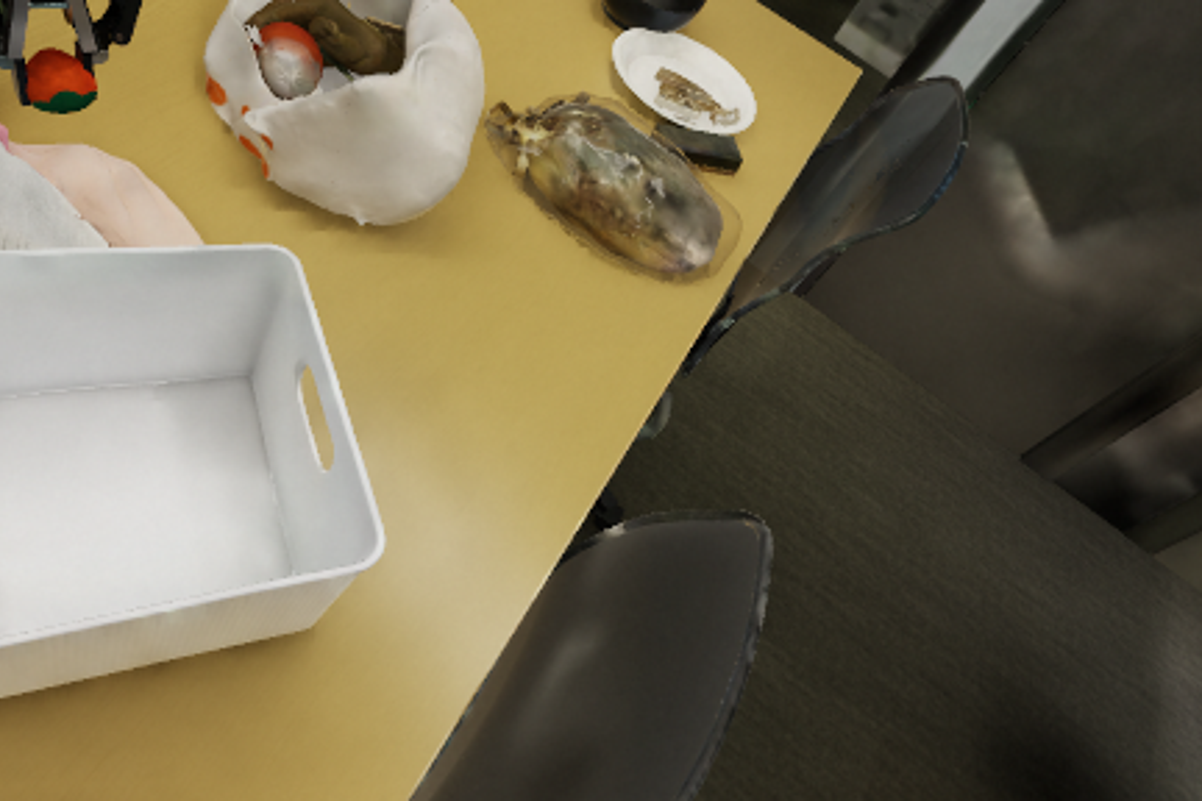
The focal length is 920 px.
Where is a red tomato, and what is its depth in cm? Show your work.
Position in the image: (57, 95)
Edge pixels: (61, 50), (61, 114)
Apparent span = 114 - 50 = 64 px
Actual span ~ 4.5 cm
Depth = focal length * actual span / apparent span = 920 * 4.5 / 64 = 64.7 cm
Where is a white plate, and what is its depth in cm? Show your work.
Position in the image: (688, 57)
Edge pixels: (612, 46), (753, 116)
Apparent span = sqrt((753 - 612)**2 + (116 - 46)**2) = 157 px
Actual span ~ 23.2 cm
Depth = focal length * actual span / apparent span = 920 * 23.2 / 157 = 135.9 cm
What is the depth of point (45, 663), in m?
0.569
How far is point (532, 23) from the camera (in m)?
1.337
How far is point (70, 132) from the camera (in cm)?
93.2
